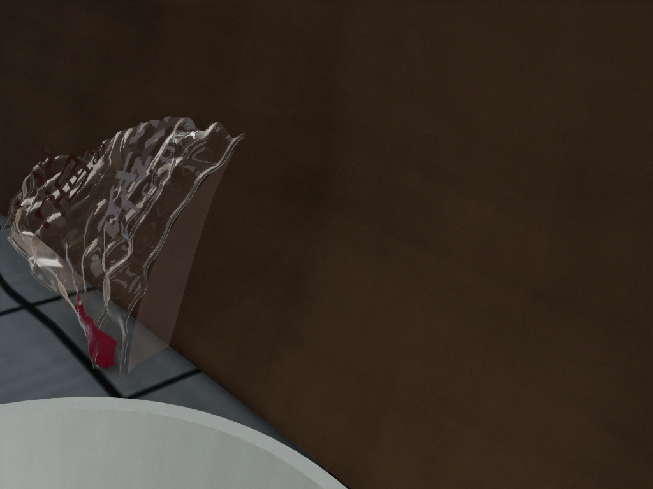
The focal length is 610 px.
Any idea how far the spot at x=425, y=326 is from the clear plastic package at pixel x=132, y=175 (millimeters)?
84 millimetres
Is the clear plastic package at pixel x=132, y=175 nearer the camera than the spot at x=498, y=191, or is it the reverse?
the spot at x=498, y=191
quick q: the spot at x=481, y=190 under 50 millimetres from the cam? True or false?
false
